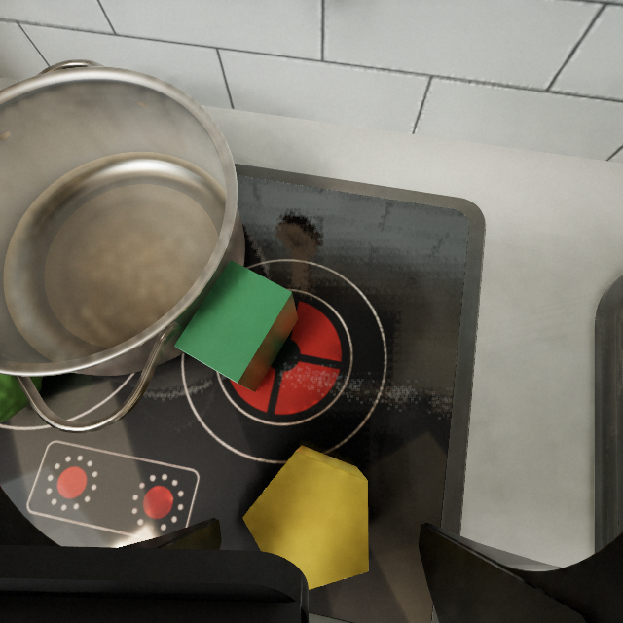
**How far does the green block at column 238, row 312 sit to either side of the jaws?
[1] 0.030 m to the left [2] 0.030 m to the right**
1

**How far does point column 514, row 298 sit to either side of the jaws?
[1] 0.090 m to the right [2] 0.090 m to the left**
1

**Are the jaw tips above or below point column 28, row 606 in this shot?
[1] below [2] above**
2

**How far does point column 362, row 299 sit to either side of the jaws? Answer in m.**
0.019 m to the right

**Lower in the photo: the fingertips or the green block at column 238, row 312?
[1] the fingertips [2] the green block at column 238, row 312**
1

